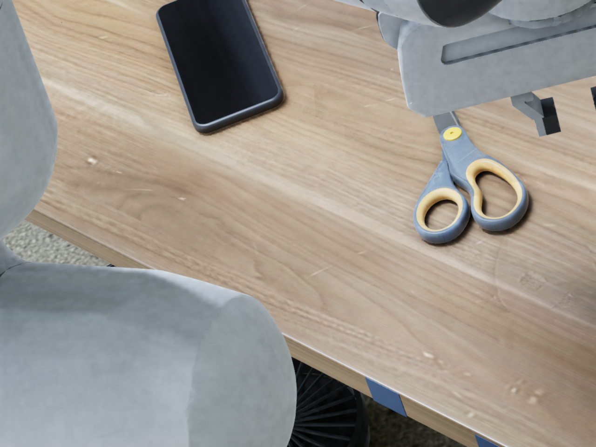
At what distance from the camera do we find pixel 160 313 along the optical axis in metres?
0.823

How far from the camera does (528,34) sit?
1189 millimetres

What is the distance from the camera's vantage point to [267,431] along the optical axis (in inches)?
32.54

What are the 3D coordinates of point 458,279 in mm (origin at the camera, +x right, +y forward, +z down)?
(111, 1358, 39)

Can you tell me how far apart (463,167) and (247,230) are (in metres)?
0.166

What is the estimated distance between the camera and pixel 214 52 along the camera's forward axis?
62.98 inches

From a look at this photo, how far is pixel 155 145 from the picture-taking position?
155.2 cm

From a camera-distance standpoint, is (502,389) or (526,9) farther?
(502,389)

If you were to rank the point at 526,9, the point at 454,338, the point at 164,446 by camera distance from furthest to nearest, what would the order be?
the point at 454,338 > the point at 526,9 > the point at 164,446

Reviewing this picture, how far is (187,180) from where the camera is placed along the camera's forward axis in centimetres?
151.1

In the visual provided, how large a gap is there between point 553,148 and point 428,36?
0.271 metres

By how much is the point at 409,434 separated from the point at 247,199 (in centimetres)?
98.0

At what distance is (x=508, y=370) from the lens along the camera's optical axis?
1287 mm

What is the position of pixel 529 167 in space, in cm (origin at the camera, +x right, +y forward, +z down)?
(16.7, 141.8, -4.0)

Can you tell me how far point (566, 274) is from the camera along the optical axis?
52.53 inches

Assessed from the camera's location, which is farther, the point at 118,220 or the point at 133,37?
the point at 133,37

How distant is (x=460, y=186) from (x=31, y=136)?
67.1cm

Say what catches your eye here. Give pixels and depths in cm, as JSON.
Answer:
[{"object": "black phone", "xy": [220, 89], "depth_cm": 156.4}]
